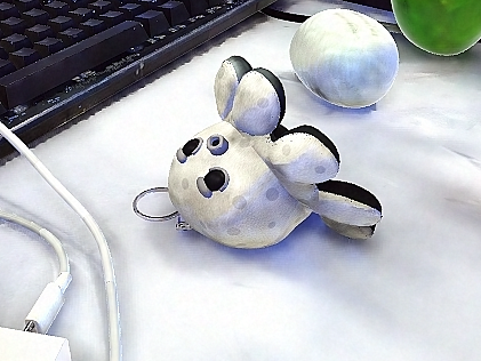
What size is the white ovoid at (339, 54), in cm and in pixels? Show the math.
Actual span ≈ 6.8 cm
Edge pixels: (295, 33), (394, 82)
Apparent span = √((394 - 295)² + (82 - 33)²) = 110 px
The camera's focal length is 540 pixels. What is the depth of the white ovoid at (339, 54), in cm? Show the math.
Depth = focal length · actual span / apparent span = 540 · 6.8 / 110 = 33.4 cm
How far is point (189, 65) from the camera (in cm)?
39.6
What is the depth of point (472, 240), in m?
0.236
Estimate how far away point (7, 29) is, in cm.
34.0
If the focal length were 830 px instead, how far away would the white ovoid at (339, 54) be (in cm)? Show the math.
Depth = focal length · actual span / apparent span = 830 · 6.8 / 110 = 51.3 cm
